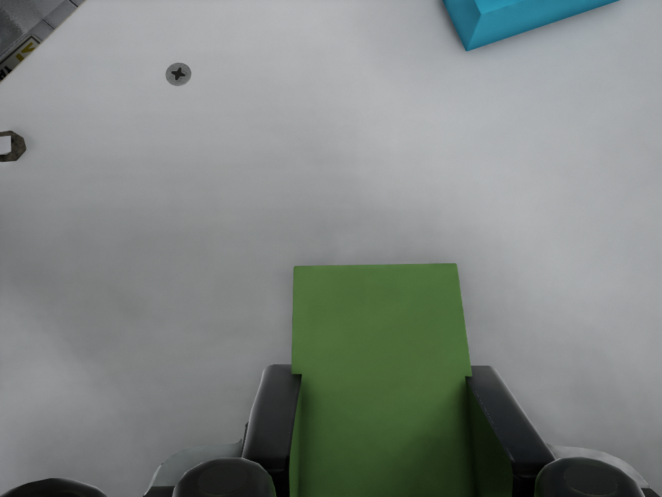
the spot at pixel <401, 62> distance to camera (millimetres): 195
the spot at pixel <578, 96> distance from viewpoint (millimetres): 193
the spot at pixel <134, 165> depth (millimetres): 187
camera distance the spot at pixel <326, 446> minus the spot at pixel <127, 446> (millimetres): -60
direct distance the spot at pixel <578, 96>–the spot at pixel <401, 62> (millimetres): 53
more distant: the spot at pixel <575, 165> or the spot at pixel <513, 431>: spot at pixel <575, 165>
